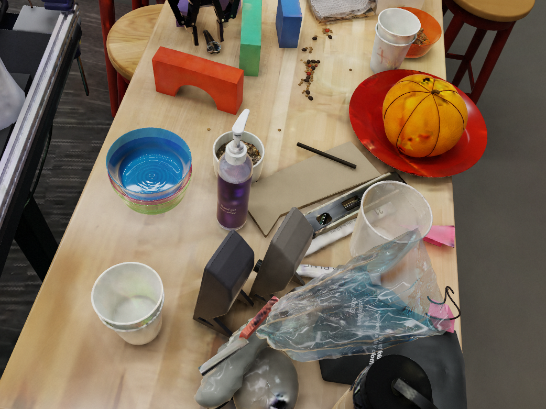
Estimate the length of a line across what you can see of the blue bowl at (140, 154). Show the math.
Physical size ≈ 11.8 cm
Opposite edges: (105, 163), (191, 163)
Size in the image = 191 - 105 = 86 px
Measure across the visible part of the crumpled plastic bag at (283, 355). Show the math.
Physical size ≈ 30.2 cm
Opposite edges: (197, 403), (435, 272)
Size in the image = √((435 - 197)² + (403 - 272)²) = 272 px
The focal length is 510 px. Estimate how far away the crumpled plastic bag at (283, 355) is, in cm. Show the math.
Depth = focal length × physical size / size in the image = 510 × 30.2 / 272 = 56.6 cm
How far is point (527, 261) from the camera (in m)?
2.009
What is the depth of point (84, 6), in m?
2.415
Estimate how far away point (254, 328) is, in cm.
56.8
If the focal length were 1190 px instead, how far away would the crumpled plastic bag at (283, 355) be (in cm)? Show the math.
Depth = focal length × physical size / size in the image = 1190 × 30.2 / 272 = 132.1 cm
